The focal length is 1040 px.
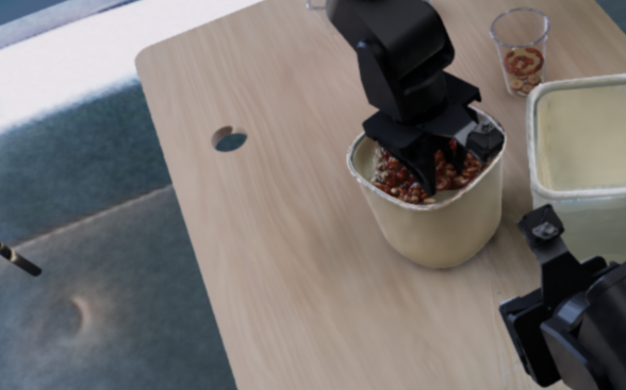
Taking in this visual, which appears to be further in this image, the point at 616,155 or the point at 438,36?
the point at 616,155

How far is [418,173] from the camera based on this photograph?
41.25 inches

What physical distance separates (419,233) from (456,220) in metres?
0.041

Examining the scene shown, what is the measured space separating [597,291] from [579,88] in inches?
16.77

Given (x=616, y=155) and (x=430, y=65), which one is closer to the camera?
(x=430, y=65)

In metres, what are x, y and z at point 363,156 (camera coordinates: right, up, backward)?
(0.055, 0.041, -1.124)

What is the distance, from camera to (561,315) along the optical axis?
79.2cm

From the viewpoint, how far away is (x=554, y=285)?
0.814 metres

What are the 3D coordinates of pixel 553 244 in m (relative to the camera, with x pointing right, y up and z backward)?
(0.187, -0.039, -0.813)

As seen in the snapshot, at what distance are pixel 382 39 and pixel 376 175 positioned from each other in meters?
0.238

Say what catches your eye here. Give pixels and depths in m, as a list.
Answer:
- clear plastic cup (515, 54): 1.213 m
- small cream bin (443, 246): 1.099 m
- cream square bin (615, 197): 0.973 m

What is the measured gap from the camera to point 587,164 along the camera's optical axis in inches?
45.19

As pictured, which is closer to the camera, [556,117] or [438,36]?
[438,36]

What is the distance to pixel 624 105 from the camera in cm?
108.3

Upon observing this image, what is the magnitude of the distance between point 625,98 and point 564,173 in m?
0.121

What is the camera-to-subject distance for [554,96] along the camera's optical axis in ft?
3.555

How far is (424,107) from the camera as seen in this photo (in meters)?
0.957

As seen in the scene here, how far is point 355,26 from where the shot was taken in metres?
0.937
